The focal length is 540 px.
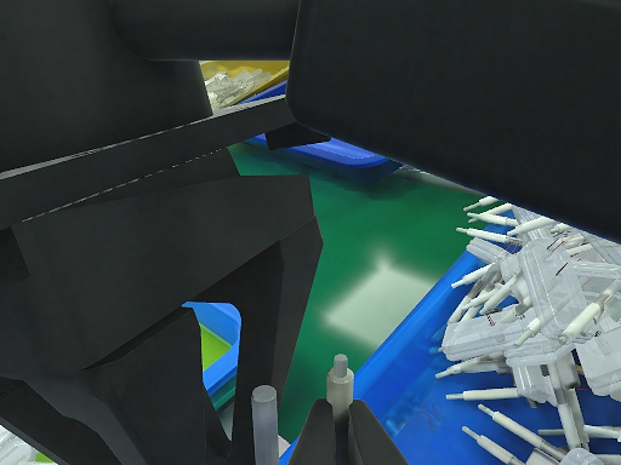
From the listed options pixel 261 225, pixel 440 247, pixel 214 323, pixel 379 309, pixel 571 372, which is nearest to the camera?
pixel 261 225

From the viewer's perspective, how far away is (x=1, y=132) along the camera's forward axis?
84 mm

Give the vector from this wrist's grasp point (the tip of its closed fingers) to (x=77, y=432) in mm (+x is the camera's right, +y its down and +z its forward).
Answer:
(-58, 7, 13)

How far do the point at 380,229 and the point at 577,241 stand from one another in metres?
0.273

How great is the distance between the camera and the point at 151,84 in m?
0.093

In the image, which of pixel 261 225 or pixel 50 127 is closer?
pixel 50 127

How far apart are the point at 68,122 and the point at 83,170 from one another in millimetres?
14

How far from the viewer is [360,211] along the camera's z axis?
554 mm

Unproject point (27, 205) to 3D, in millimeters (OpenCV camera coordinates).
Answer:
(-36, -3, 70)

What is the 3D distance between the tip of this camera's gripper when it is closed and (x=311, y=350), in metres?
0.302

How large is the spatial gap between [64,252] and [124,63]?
1.38 inches

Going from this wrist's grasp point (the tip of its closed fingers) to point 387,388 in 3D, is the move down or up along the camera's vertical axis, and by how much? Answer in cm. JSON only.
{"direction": "down", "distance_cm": 4.6}

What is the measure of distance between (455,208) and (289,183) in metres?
0.421

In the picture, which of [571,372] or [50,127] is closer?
[50,127]

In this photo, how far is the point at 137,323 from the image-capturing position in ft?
0.269

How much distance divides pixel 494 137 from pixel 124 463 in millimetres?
87

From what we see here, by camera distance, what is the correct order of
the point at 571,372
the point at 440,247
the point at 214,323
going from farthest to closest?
the point at 440,247
the point at 214,323
the point at 571,372

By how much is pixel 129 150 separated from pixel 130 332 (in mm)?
28

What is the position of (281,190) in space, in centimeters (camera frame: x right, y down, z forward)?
(-0.6, -0.9, 11.9)

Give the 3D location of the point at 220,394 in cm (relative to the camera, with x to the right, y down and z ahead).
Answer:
(-5.4, 9.8, 32.9)

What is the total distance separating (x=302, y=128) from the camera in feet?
0.452

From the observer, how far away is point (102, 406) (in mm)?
81

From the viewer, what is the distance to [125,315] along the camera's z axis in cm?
8.1

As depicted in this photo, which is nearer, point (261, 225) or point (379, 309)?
point (261, 225)

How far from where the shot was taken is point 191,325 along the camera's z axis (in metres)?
0.091

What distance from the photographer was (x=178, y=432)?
97mm

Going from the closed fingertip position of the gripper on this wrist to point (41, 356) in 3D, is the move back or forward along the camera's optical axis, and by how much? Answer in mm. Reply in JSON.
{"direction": "back", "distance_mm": 37}
